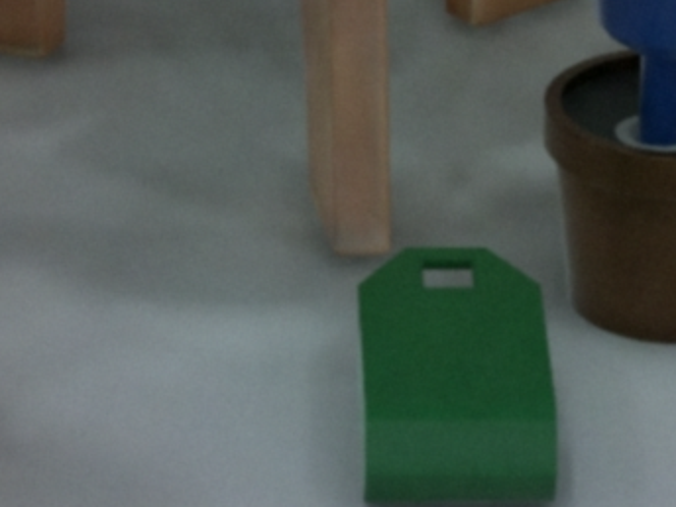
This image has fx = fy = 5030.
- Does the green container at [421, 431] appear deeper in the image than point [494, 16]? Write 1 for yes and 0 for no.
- 0
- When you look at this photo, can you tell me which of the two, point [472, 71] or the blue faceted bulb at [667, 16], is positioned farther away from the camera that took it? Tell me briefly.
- It would be point [472, 71].
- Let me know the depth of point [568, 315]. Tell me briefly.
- 125 centimetres from the camera.
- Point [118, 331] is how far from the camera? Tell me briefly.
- Roughly 124 centimetres from the viewpoint.
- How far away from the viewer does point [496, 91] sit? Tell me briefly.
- It's 137 centimetres away.
